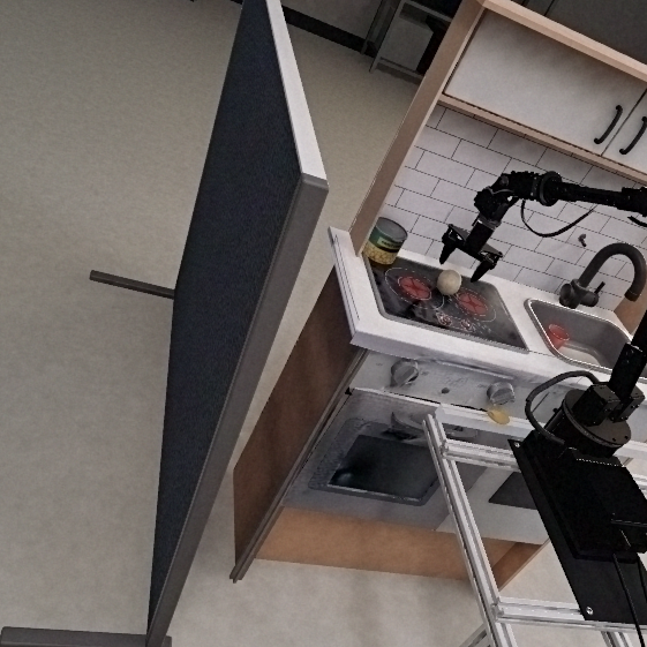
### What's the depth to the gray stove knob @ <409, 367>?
Approx. 100.8 cm.

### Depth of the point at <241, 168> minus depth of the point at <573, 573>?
Approx. 25.8 cm.

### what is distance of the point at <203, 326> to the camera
Approx. 117.4 cm.

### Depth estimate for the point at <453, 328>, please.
Approx. 105.9 cm.

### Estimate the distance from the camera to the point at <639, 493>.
Approx. 85.5 cm.

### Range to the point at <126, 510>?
Approx. 137.7 cm.

